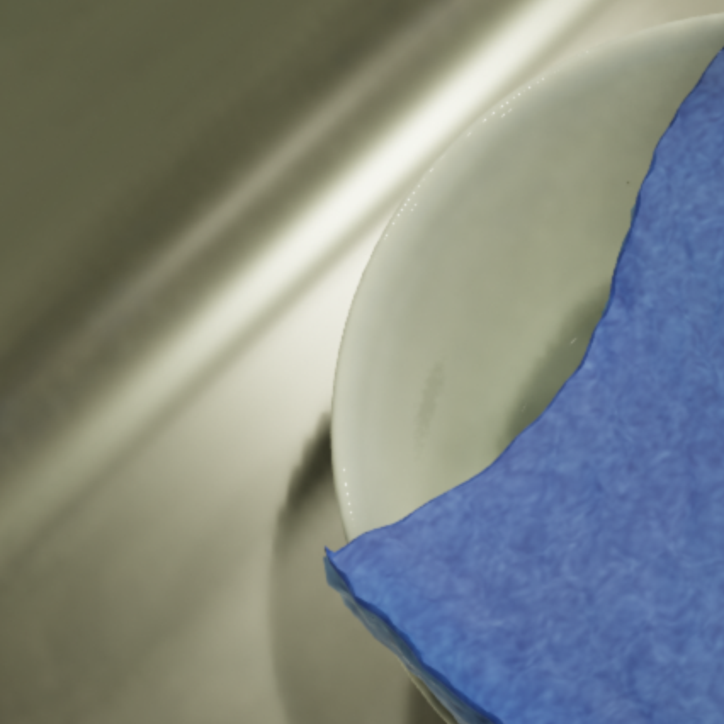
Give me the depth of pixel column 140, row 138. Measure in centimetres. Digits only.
24.7
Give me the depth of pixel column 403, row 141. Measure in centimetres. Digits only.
26.8
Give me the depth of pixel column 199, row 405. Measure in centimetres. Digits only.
25.5
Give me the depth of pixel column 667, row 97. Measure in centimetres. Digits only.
21.7
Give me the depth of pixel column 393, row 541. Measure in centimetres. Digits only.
16.8
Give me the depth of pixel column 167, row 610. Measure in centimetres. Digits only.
24.2
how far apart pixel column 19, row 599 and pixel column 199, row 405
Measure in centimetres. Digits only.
4.2
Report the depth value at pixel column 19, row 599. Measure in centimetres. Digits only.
24.5
